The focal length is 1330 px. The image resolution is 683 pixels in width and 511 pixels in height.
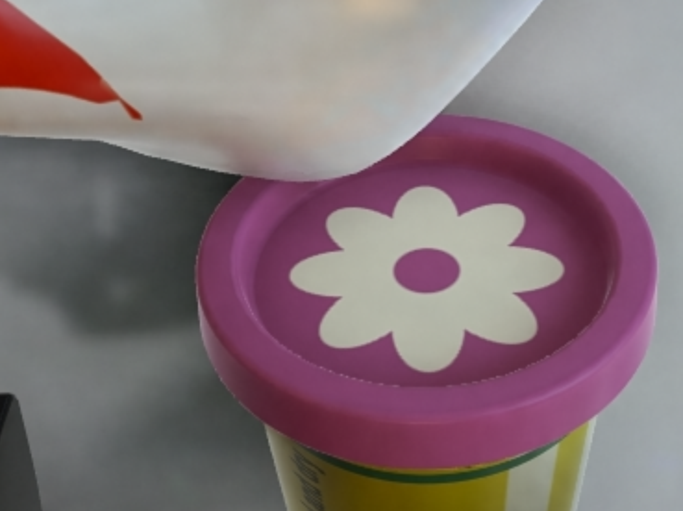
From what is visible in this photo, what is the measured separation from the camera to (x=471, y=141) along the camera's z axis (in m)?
0.166

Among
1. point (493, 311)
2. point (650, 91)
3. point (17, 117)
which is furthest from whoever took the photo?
point (650, 91)

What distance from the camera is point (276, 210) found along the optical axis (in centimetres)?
16.1

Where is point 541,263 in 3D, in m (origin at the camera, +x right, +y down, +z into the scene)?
(0.023, 0.001, 0.152)

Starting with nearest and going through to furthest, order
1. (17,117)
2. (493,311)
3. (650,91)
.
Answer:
(17,117)
(493,311)
(650,91)

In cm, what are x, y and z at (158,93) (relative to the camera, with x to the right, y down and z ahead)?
(-1.8, -1.6, 13.1)

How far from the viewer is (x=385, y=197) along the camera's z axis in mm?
164

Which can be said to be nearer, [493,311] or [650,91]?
[493,311]

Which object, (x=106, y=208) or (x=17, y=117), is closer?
(x=17, y=117)

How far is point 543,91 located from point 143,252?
5.9cm

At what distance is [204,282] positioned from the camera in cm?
14.7

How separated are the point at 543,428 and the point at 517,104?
0.173 ft

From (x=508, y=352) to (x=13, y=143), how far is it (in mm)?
74

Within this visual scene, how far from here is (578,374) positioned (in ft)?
0.436

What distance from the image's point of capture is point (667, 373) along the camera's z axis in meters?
0.192

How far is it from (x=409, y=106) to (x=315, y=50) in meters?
0.013

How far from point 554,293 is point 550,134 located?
32 mm

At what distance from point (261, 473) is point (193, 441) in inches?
0.46

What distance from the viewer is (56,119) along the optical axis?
0.128 m

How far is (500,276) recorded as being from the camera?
151 millimetres

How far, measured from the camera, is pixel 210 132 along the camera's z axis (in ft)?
0.456

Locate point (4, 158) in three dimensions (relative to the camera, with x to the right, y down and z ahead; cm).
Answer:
(-4.4, -1.3, 17.8)
